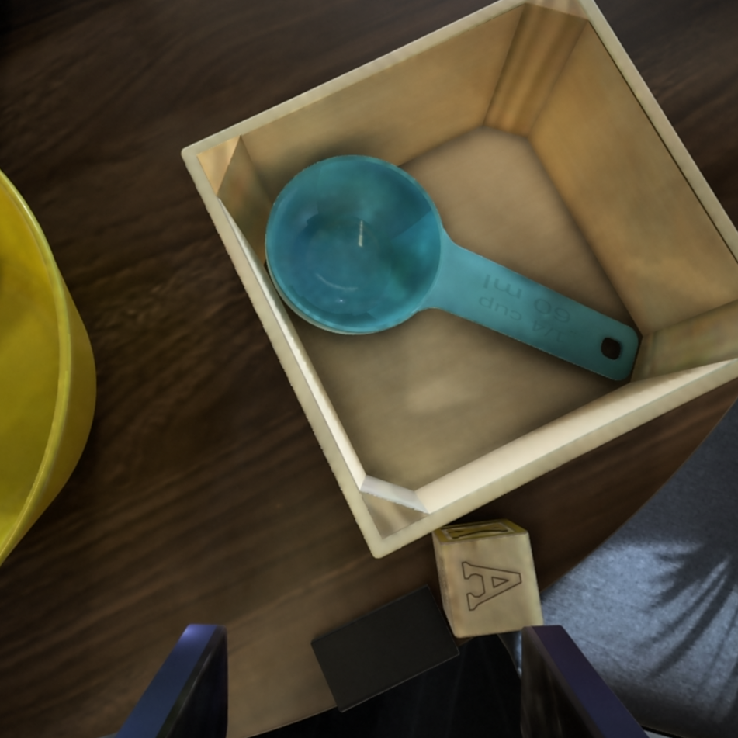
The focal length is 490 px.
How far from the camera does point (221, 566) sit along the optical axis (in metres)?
0.188

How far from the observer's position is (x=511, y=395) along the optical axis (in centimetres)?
19.1

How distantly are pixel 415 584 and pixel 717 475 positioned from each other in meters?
0.817

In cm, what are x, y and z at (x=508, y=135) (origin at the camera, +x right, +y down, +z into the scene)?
(5.8, -9.8, 20.6)

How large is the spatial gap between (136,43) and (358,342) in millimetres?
170

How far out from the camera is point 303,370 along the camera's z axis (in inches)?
5.43

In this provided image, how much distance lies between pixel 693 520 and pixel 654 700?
0.952 ft

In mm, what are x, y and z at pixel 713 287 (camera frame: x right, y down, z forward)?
(105, -25, 150)

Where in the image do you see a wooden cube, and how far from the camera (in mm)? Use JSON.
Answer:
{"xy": [472, 603], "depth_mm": 156}

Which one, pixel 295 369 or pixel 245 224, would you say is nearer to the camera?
pixel 295 369

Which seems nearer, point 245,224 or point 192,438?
point 245,224

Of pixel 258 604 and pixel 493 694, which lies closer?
pixel 258 604

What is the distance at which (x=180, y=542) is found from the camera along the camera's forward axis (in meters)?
0.189

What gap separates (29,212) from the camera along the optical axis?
0.138 meters

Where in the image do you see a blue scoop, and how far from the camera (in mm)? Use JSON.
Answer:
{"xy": [358, 217], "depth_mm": 192}

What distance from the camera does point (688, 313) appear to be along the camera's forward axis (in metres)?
0.165

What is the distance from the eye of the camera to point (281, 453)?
193 mm

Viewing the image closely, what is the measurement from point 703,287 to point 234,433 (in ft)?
0.565

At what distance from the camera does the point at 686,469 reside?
792mm
